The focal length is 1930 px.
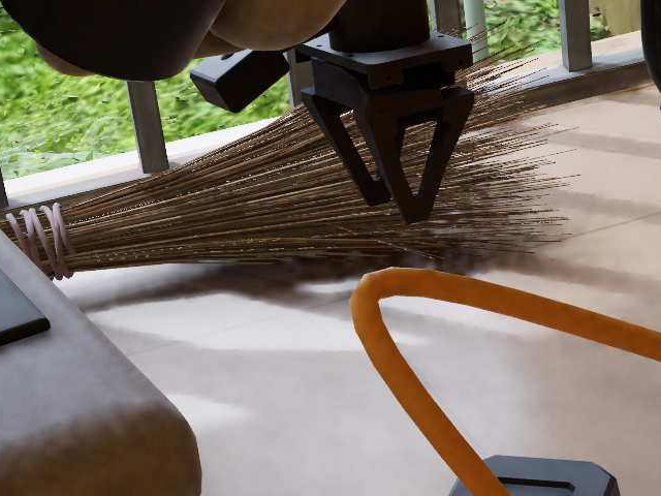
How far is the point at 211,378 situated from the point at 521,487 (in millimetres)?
344

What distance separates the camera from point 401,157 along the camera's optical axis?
5.220ft

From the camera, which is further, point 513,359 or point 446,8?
point 446,8

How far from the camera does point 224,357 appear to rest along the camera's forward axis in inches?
58.06

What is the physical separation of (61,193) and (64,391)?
2.328ft

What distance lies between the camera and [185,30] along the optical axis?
2.387 ft

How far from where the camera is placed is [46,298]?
1.150 m

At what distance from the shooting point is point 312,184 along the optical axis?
157.5 centimetres

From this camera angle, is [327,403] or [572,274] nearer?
[327,403]

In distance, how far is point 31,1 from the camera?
716 millimetres

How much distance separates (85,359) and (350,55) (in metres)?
0.223

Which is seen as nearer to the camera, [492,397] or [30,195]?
[492,397]

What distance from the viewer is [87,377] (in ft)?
3.444

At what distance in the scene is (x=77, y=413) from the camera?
1016 millimetres

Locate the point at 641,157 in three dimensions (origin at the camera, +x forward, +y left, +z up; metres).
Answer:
(1.720, -0.277, 0.080)

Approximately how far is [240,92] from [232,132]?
0.850 meters

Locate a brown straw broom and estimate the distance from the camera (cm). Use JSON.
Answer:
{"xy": [238, 219], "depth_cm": 157.0}

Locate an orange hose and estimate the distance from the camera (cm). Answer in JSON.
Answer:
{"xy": [426, 285], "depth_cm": 98.4}

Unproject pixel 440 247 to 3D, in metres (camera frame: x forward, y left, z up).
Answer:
(1.596, -0.091, 0.000)
